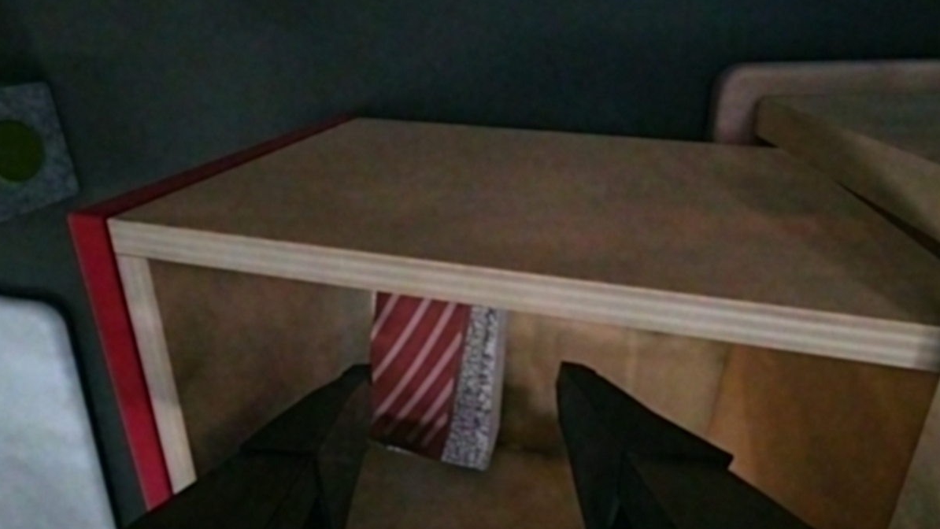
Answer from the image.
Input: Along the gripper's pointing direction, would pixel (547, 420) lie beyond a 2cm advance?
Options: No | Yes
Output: Yes
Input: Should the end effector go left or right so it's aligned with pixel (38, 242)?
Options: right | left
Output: left
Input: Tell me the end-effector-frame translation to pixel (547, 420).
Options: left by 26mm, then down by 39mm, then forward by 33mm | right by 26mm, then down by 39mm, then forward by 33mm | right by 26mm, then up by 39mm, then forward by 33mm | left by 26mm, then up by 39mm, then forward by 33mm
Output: right by 26mm, then down by 39mm, then forward by 33mm
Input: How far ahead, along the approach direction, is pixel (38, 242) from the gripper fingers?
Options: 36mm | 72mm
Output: 72mm
